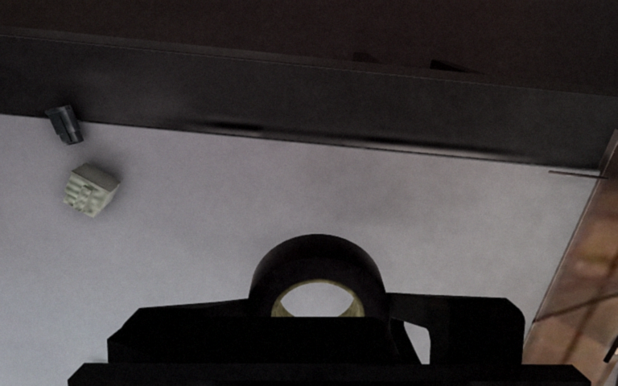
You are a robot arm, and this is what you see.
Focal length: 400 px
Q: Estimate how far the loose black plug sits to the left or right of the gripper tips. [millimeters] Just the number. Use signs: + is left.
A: 119
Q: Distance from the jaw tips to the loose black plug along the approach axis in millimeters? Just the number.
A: 22
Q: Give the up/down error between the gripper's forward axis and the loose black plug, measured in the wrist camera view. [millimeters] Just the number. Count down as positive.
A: -82
